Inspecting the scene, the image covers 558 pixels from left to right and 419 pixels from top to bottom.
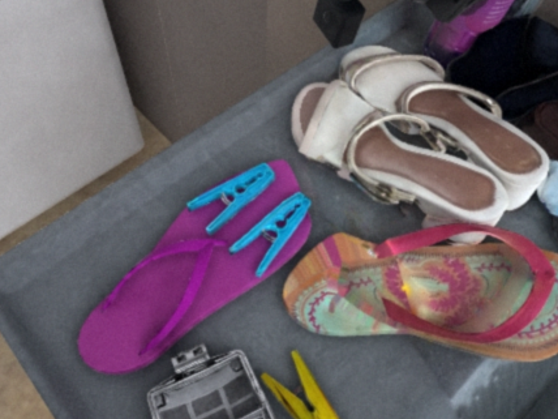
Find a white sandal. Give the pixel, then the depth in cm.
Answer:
(330, 145), 49.5 cm

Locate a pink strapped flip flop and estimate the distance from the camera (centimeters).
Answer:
[483,313], 43.6 centimeters

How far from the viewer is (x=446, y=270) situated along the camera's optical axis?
1.490 ft

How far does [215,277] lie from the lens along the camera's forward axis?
0.444 metres

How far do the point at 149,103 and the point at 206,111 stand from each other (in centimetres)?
42.0

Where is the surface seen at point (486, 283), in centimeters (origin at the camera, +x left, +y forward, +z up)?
(-17.5, 44.9, -6.2)

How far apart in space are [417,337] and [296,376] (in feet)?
0.342

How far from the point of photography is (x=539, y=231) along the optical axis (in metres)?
0.489

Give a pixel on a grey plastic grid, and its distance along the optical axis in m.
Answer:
[223, 418], 0.394 m

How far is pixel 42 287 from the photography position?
0.443 meters

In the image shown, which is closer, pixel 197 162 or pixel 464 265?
pixel 464 265

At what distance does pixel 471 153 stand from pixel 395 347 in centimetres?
18.9

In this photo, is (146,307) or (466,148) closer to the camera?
(146,307)

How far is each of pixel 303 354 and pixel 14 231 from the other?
56.35 inches

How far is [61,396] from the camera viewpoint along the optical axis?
1.269ft

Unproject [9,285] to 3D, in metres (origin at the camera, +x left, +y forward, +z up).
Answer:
(0.223, 0.435, -0.062)

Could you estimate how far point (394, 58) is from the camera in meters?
0.558

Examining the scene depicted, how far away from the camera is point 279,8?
0.869 m

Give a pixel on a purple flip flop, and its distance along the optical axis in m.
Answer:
(153, 319), 0.424 m

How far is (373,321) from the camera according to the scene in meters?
0.430

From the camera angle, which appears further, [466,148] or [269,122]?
[269,122]
